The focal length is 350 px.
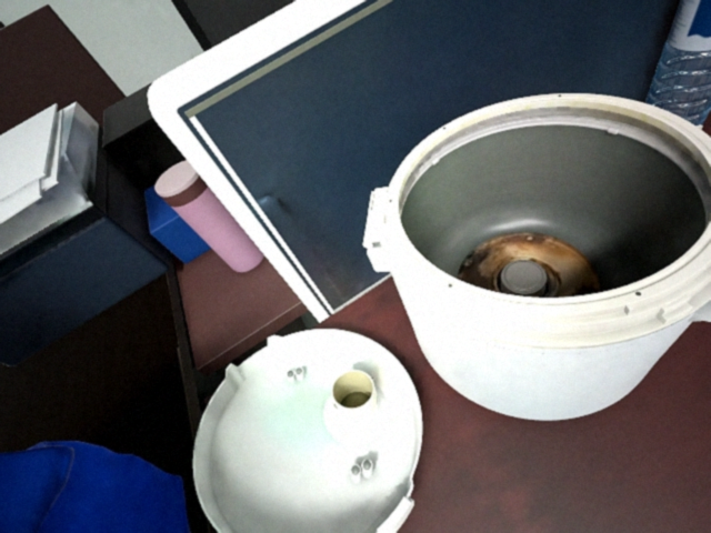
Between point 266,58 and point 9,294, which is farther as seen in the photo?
point 9,294

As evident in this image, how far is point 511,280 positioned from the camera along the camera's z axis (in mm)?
304

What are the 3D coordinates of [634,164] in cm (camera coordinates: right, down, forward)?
(20.4, -7.4, 25.7)

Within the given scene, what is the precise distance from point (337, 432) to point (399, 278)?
19.9cm

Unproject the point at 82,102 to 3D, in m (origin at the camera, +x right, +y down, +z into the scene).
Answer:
(-0.614, -0.369, 0.792)

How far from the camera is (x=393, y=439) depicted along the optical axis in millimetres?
333

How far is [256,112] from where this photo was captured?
0.867 ft

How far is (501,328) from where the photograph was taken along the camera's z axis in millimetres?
188

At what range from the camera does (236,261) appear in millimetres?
524

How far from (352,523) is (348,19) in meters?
0.39

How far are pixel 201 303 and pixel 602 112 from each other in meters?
0.53

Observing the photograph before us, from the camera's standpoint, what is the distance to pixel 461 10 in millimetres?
289

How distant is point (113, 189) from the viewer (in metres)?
0.55

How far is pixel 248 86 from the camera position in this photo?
9.89 inches

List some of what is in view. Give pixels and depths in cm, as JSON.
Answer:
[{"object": "white cooker lid", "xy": [308, 462], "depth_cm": 33.4}, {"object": "white container", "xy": [528, 323], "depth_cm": 17.6}]

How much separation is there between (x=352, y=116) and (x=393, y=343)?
0.24m

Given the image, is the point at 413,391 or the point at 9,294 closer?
the point at 413,391

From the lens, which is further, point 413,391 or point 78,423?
point 78,423
